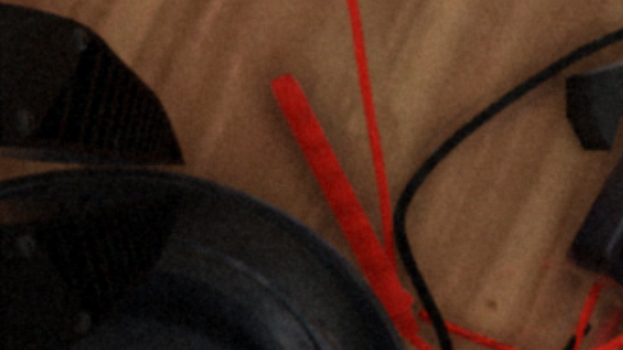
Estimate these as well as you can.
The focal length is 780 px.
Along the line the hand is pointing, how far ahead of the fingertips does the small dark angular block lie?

10.2 centimetres.

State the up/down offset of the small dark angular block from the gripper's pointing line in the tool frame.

Up: 2.3 centimetres.

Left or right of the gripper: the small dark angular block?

Right.

